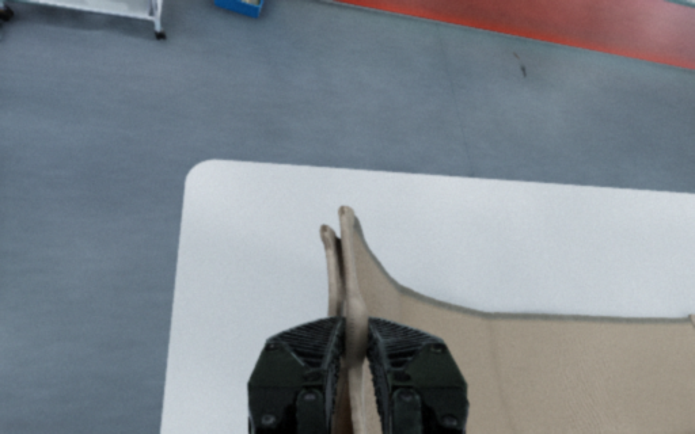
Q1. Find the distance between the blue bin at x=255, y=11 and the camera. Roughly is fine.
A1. 1.7 metres or so.

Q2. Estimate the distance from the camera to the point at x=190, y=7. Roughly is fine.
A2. Looks like 1.7 metres.

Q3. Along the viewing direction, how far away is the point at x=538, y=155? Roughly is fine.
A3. Its depth is about 1.9 metres.

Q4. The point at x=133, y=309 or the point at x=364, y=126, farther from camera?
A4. The point at x=364, y=126 is the farther one.

